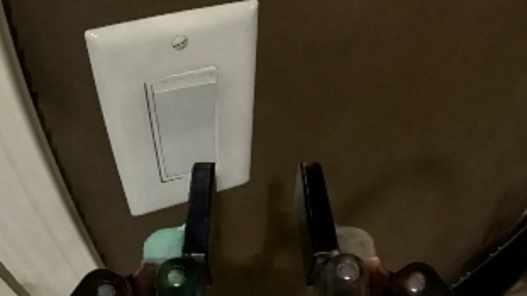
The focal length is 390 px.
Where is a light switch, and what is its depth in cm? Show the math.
Location: (194, 102)
Edges: (159, 129), (215, 121)
Size in pixels = sqrt((215 - 159)^2 + (129 - 121)^2) = 57 px
Physical size ≈ 2.7 cm
Distance = focal length * physical size / size in pixels = 390 * 2.7 / 57 = 18.5 cm
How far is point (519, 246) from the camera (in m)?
1.29
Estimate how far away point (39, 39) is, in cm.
13.7
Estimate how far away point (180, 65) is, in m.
0.17
